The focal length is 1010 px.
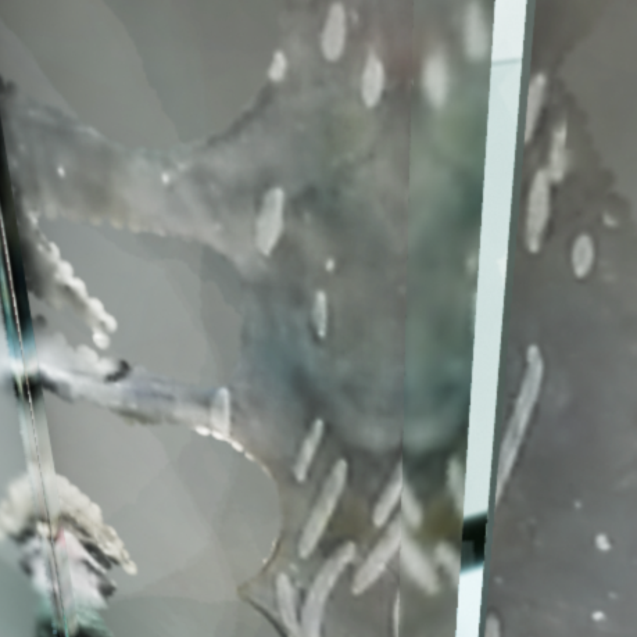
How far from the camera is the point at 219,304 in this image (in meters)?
0.351

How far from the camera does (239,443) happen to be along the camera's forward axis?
0.367 m

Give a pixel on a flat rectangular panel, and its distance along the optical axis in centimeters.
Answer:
[450,185], 14.8 centimeters

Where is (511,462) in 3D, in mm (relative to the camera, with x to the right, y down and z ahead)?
(63, 47, 324)

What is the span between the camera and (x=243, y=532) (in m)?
0.380

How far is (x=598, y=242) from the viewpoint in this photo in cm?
29.0

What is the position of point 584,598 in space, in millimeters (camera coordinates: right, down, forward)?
(90, 94, 328)

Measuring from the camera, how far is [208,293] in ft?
1.154

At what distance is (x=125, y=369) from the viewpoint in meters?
0.378

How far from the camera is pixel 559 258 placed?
0.296m

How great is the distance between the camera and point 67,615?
427 millimetres
